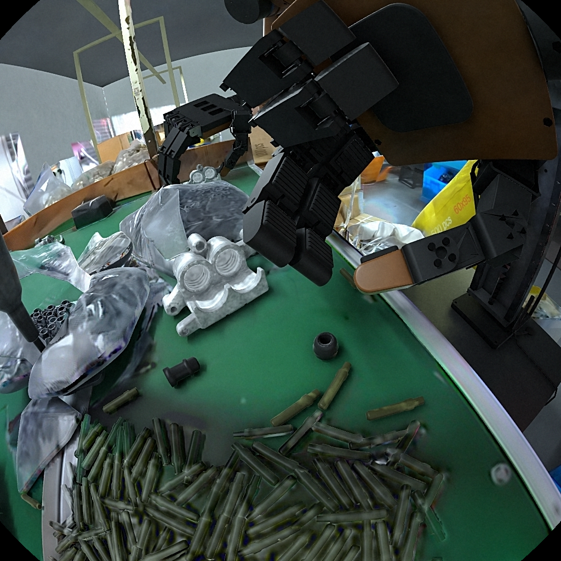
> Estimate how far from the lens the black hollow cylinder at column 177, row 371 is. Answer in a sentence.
The camera is separated from the black hollow cylinder at column 177, row 371 by 148 mm.
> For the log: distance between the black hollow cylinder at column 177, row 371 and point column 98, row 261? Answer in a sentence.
Measured in 3D, the distance from the black hollow cylinder at column 177, row 371 to point column 98, row 261 is 173 mm.
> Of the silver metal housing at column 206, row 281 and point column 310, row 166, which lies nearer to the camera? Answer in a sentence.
Weighing the silver metal housing at column 206, row 281 against point column 310, row 166 for camera distance, the nearer is point column 310, row 166.
